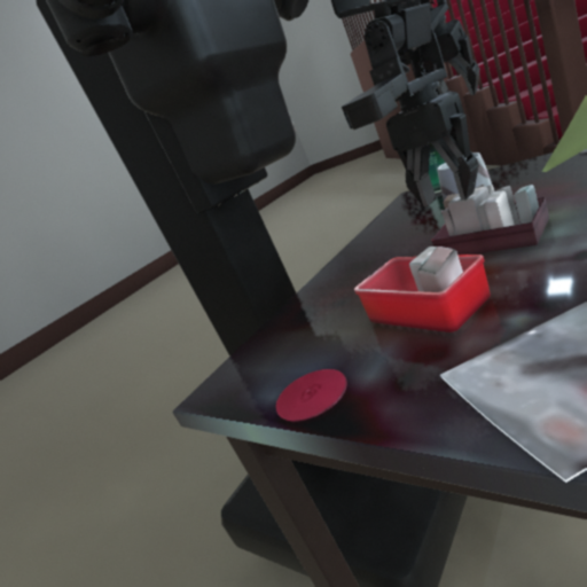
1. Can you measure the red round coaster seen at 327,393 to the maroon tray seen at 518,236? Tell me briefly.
About 0.365 m, straight-line.
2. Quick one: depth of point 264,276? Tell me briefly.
0.996 m or so.
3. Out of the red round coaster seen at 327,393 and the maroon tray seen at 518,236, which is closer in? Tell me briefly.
The red round coaster is the nearer one.
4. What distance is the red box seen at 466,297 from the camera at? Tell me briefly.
I'd estimate 0.521 m.
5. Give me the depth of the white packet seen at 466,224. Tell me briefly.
Depth: 0.675 m.
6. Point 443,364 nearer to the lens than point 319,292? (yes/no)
Yes.
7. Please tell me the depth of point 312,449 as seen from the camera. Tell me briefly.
Roughly 0.470 m from the viewpoint.
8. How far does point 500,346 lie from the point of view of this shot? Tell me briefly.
It's 0.447 m away.
